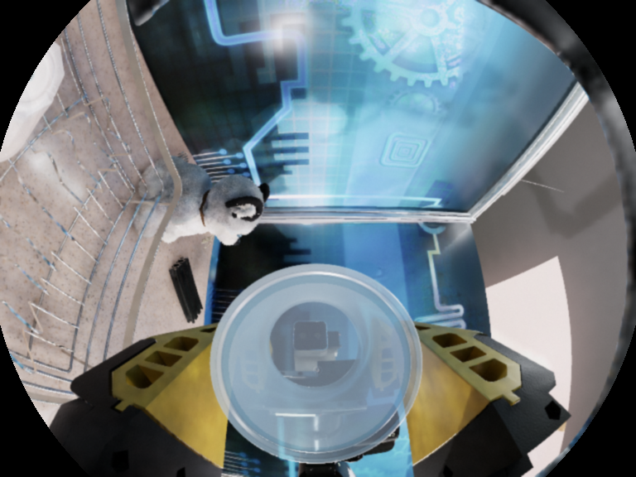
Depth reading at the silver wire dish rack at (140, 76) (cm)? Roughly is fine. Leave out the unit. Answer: 15
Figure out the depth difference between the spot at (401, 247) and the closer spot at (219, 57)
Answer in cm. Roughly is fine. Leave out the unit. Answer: 45
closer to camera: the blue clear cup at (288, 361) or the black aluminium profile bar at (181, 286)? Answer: blue clear cup
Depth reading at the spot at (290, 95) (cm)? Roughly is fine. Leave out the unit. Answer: 37
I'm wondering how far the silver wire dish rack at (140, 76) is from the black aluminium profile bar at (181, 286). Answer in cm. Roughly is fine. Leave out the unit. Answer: 40
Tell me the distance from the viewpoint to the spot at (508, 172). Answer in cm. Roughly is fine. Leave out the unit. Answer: 50
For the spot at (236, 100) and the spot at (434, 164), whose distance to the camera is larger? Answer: spot at (434, 164)
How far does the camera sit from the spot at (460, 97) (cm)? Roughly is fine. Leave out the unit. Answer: 34
